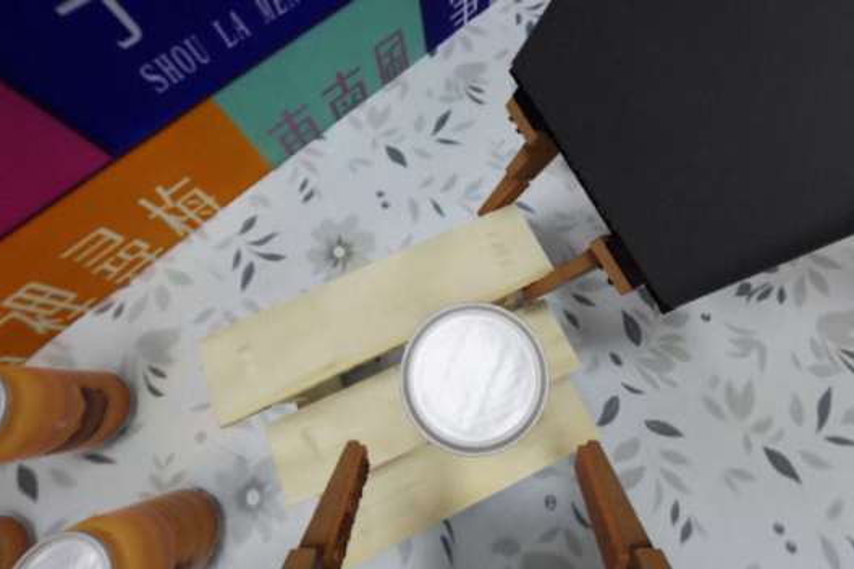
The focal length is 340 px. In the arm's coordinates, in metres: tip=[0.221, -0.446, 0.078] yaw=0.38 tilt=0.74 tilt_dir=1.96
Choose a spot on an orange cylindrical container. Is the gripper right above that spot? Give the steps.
Orange cylindrical container: pixel (75, 417)
Going straight down, the gripper lands at: (472, 449)
Offset right in the image ~ -0.293 m
Offset up in the image ~ 0.003 m
Image right, in the arm's axes = (cos(yaw), sin(yaw)) = (cos(0.38), sin(0.38)) = (0.929, 0.371)
Image up, in the arm's axes = (-sin(yaw), cos(yaw)) = (-0.371, 0.929)
Move = offset right * image right + offset up * image up = -0.293 * (0.929, 0.371) + 0.003 * (-0.371, 0.929) = (-0.273, -0.106) m
New position = tip + move = (0.221, -0.446) + (-0.273, -0.106) = (-0.052, -0.552) m
Distance to move = sqrt((-0.273)**2 + (-0.106)**2) = 0.293 m
Lined up (within 0.02 m)? 0.293 >= 0.02, so no
